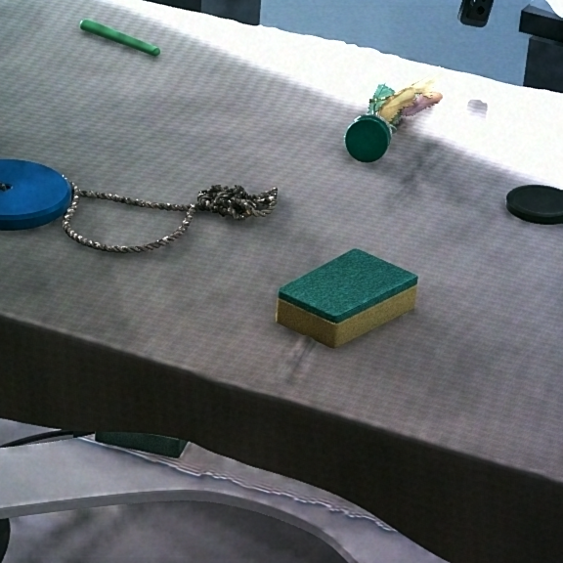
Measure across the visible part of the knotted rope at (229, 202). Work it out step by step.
Actual size: about 6.3 cm
Endpoints: (199, 202), (276, 202)
Size in pixels = 276 - 199 = 77 px
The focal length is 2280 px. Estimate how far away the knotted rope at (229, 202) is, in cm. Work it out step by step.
Distance = focal length * actual size / size in pixels = 2280 * 6.3 / 77 = 186.5 cm
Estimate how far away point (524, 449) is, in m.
1.568
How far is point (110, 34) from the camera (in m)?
2.139
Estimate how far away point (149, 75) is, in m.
2.080
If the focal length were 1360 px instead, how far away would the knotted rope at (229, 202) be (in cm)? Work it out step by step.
Distance = focal length * actual size / size in pixels = 1360 * 6.3 / 77 = 111.3 cm
